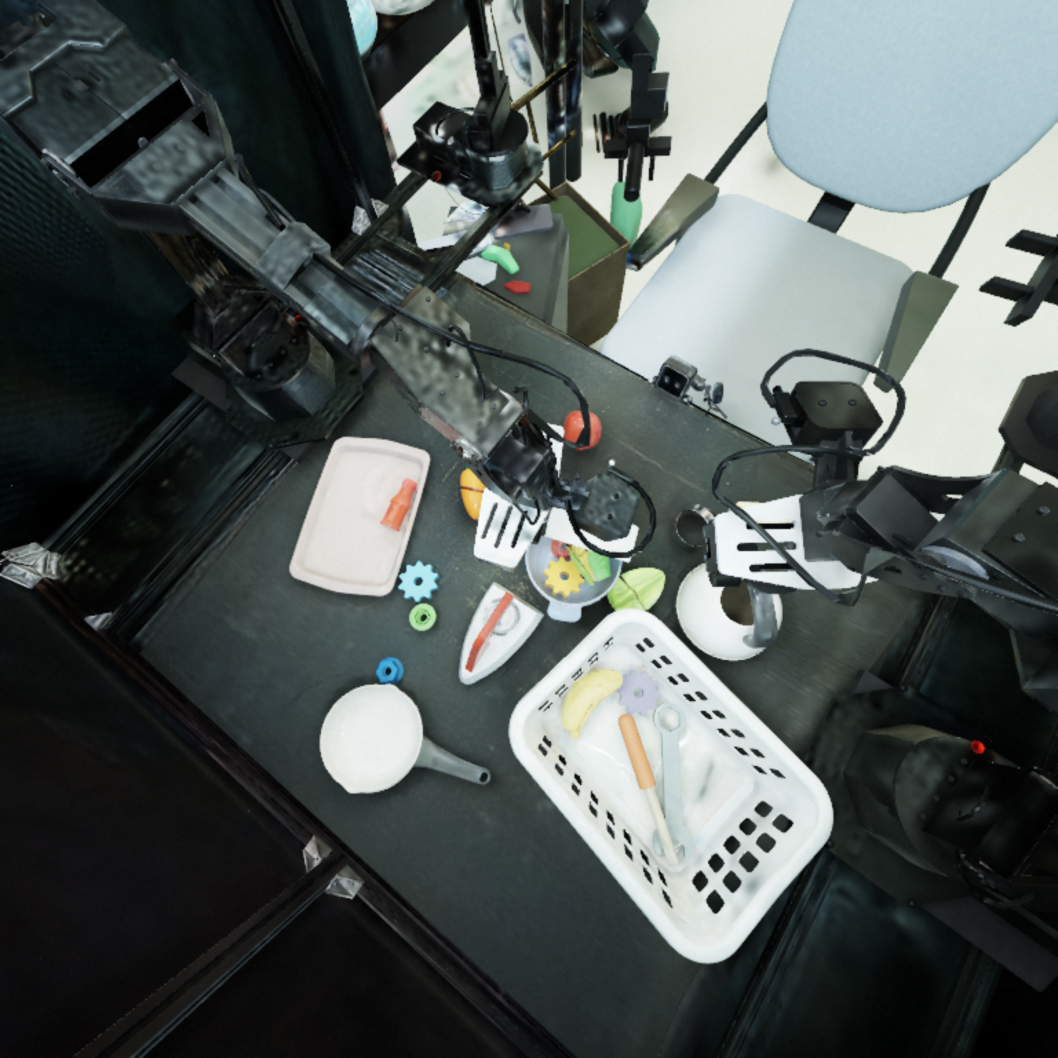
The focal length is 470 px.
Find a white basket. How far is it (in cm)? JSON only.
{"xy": [733, 798], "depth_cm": 53.5}
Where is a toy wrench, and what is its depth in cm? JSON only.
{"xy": [675, 798], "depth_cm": 52.8}
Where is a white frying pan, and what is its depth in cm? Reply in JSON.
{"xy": [369, 721], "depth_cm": 57.9}
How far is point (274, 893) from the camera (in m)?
0.454
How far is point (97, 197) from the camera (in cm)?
28.4
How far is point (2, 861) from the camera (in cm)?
32.7
